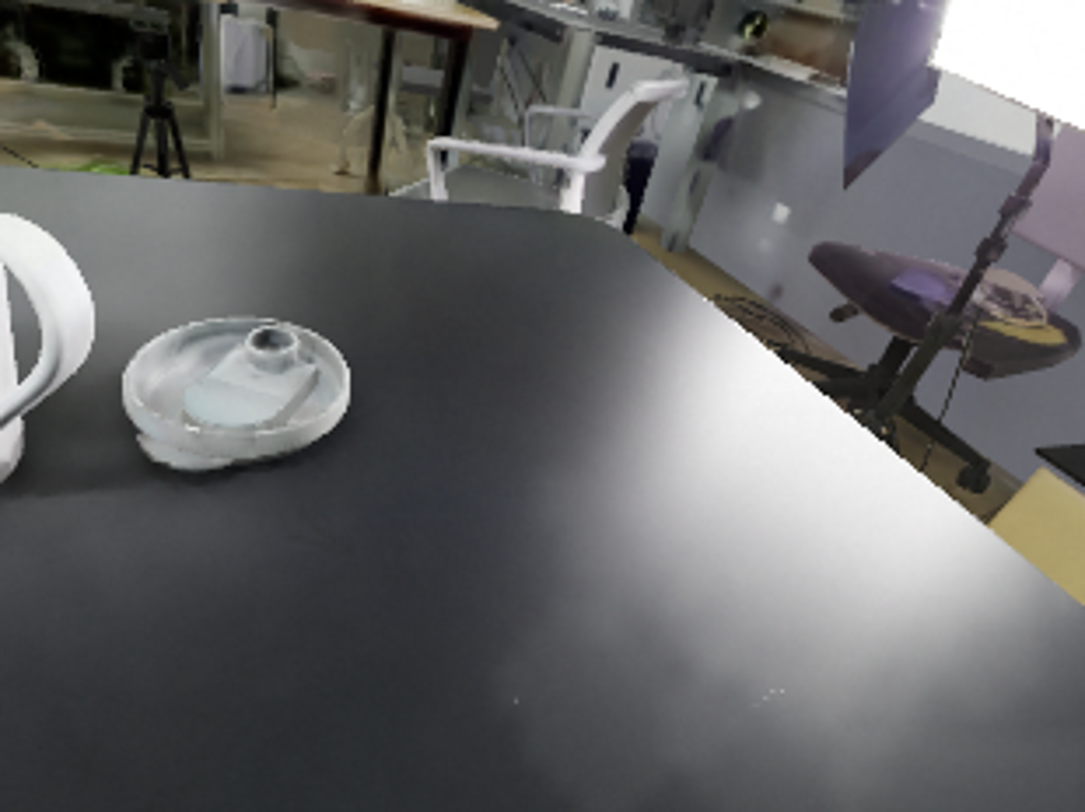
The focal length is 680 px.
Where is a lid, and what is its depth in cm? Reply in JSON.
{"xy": [232, 369], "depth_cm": 29.6}
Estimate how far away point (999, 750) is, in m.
0.223
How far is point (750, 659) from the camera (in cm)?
23.3
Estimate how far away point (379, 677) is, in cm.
20.0
